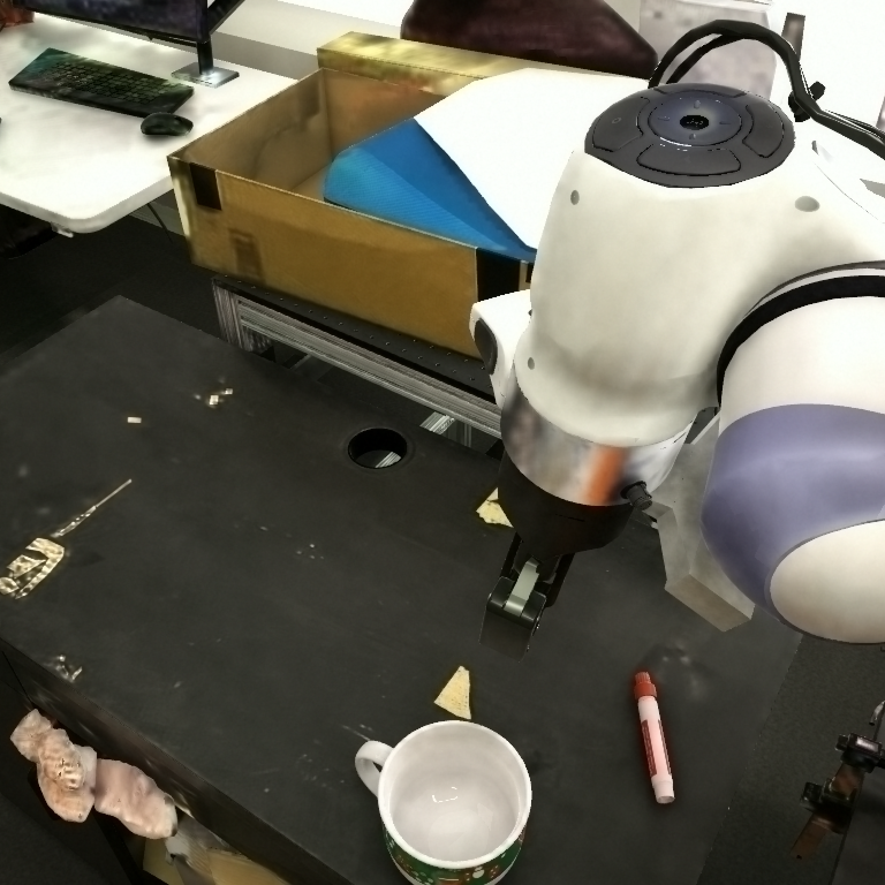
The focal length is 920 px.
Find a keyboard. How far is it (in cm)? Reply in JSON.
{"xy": [88, 82], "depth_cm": 194.6}
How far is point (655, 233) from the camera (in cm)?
31.4
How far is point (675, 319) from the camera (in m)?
0.337
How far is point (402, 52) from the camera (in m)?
1.367
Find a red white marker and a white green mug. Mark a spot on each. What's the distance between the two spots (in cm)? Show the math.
Red white marker: pixel (652, 739), depth ~ 82.5 cm
White green mug: pixel (452, 796), depth ~ 79.4 cm
Offset across the image ~ 18.4 cm
Depth offset = 82.5 - 79.4 = 3.1 cm
Distance = sqrt(offset across the image**2 + depth offset**2) = sqrt(18.4**2 + 3.1**2) = 18.7 cm
